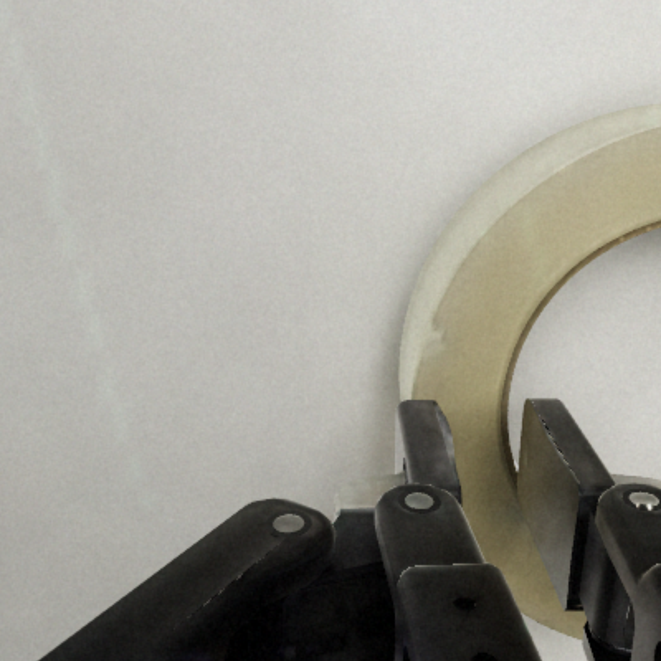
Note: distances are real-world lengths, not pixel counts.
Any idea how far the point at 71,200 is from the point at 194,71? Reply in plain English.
The actual distance between the point at 71,200 and the point at 194,71 is close to 38 millimeters.
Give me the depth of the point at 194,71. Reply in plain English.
The point at 194,71 has a depth from the camera of 182 millimeters.
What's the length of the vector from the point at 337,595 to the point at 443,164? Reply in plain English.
distance from the point at 337,595 to the point at 443,164 is roughly 101 millimeters
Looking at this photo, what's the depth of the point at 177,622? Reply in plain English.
From the viewpoint of this photo, the point at 177,622 is 101 millimeters away.
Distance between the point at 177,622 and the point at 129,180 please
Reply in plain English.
The Euclidean distance from the point at 177,622 to the point at 129,180 measures 112 millimeters.
